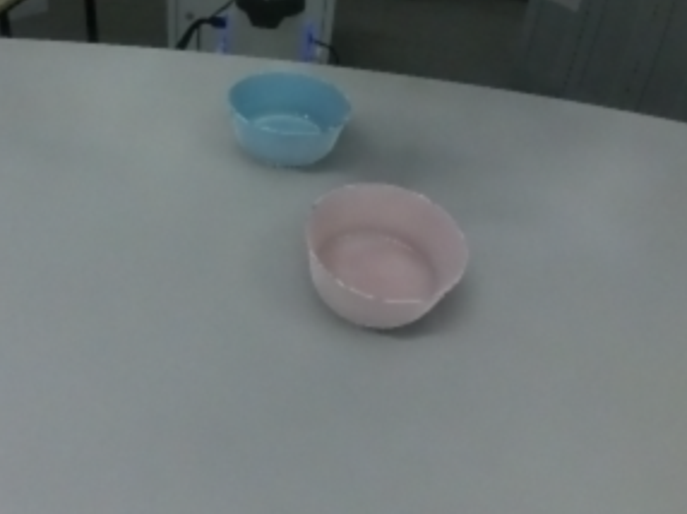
- the blue bowl near x=284, y=106 depth (from camera): 552 millimetres
- spatial distance the blue bowl near x=284, y=106 to the pink bowl near x=411, y=255: 229 millimetres
- deeper object, the pink bowl near x=411, y=255 vs the surface at x=178, y=313: the pink bowl near x=411, y=255
